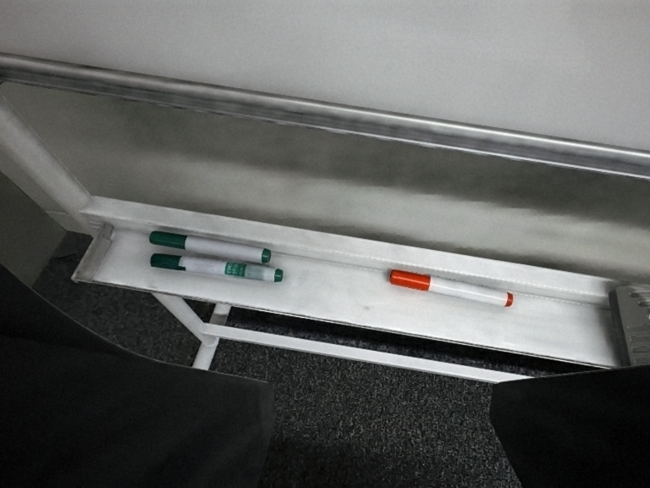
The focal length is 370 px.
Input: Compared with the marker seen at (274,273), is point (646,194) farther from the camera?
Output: yes
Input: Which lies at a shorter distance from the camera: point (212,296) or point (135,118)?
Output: point (212,296)
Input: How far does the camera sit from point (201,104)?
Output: 246 mm
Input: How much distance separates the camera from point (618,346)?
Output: 367 mm
